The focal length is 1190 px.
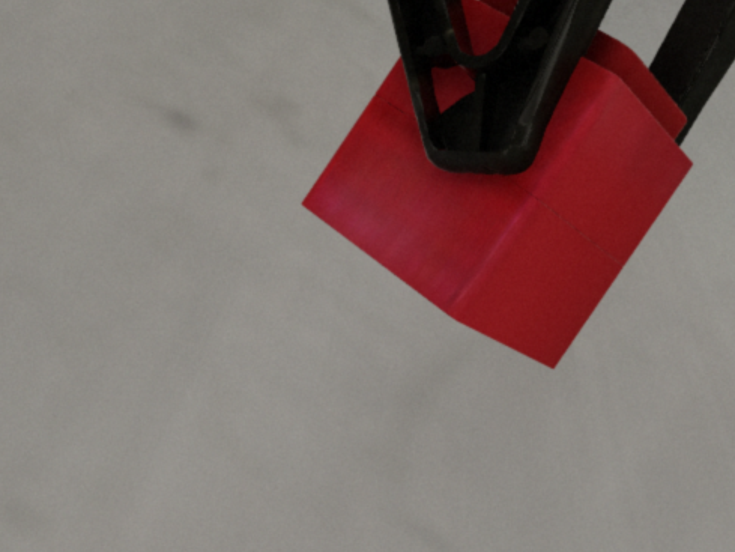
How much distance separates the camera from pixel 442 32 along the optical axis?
6.02 inches

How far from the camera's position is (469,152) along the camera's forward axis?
0.147m

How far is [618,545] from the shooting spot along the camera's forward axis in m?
0.277

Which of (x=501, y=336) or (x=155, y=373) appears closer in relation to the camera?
(x=501, y=336)

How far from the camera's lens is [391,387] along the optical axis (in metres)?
0.287

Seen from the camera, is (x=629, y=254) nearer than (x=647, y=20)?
Yes

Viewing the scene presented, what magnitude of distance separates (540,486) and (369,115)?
0.145 metres

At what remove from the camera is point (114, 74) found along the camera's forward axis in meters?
0.332

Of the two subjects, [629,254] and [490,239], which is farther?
[629,254]

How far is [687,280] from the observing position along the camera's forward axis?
361 mm

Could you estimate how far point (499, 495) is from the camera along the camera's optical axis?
0.904ft

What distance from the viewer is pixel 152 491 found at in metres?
0.246

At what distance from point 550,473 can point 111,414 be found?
10.4cm

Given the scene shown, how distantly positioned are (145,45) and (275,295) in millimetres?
95

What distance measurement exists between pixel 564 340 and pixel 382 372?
0.124 meters

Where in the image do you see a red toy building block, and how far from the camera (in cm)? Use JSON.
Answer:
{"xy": [549, 272], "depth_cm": 15.6}

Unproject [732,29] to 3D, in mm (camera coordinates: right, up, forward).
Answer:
(55, 37, 175)

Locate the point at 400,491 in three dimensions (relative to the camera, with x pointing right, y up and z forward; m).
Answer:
(0.008, -0.048, 0.267)
